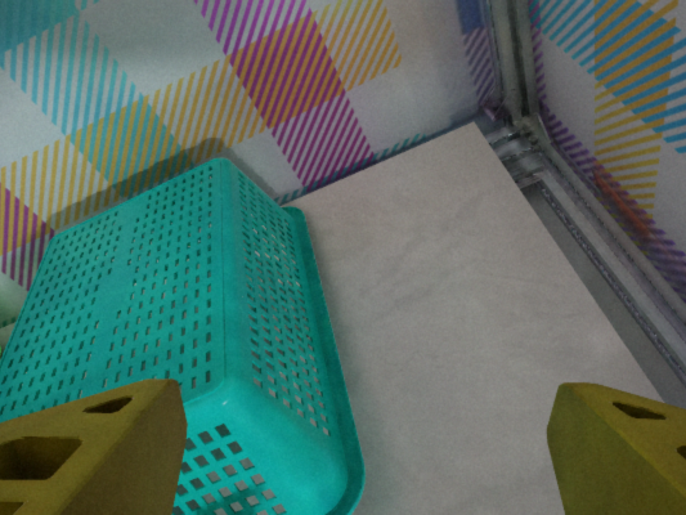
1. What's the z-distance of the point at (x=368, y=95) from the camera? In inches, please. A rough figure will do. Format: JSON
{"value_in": 22}
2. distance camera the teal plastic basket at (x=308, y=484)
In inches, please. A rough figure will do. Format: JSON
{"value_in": 13}
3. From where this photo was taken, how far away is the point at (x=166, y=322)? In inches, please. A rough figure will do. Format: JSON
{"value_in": 14}
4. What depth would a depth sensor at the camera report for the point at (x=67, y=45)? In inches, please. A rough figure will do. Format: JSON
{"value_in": 18}
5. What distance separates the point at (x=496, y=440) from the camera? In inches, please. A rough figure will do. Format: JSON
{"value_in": 15}
